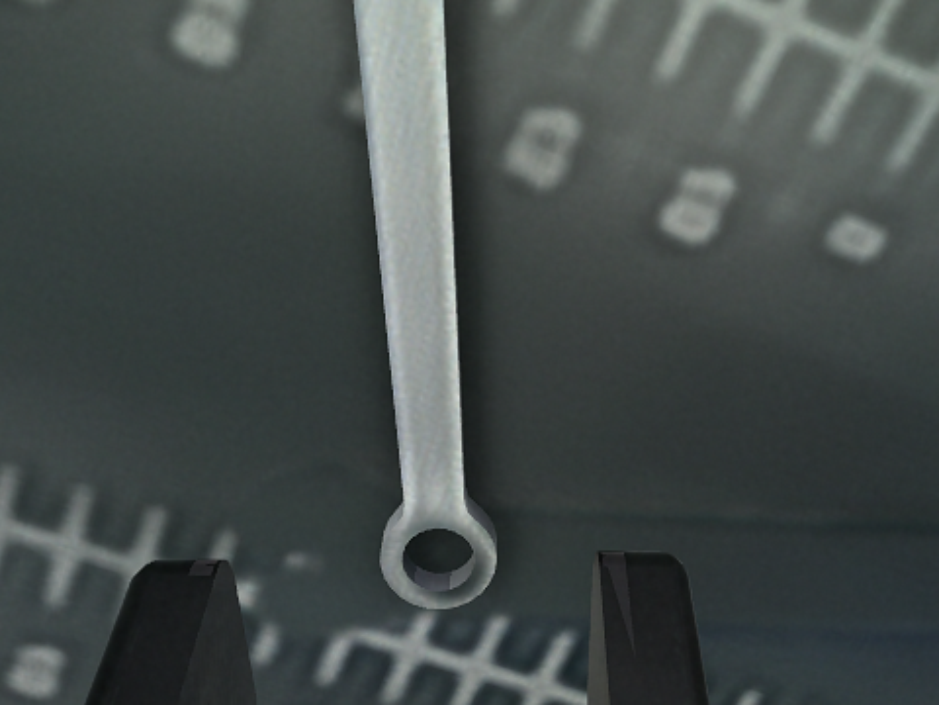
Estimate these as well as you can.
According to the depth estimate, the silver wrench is 136 millimeters from the camera.
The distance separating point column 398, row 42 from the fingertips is 67 millimeters.
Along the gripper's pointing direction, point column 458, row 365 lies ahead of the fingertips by 57 millimeters.
